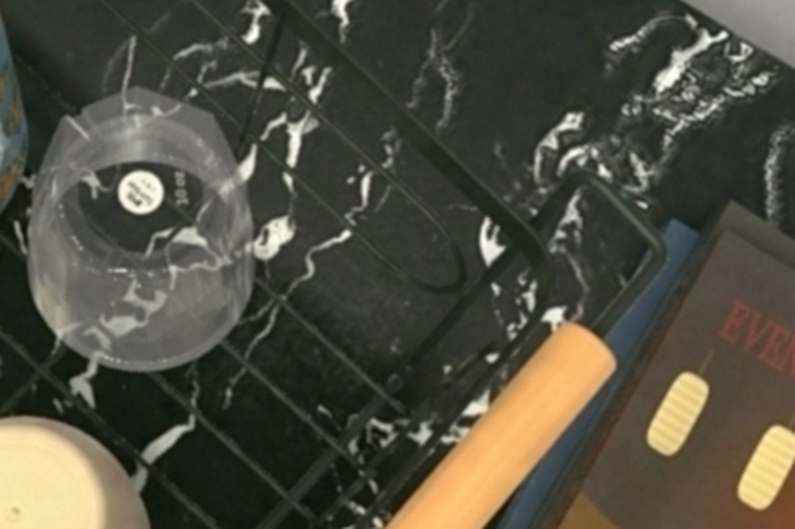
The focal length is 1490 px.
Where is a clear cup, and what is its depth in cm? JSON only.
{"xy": [104, 220], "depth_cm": 46.9}
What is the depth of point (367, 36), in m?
0.61
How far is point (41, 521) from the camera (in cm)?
42.4
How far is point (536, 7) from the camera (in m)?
0.63
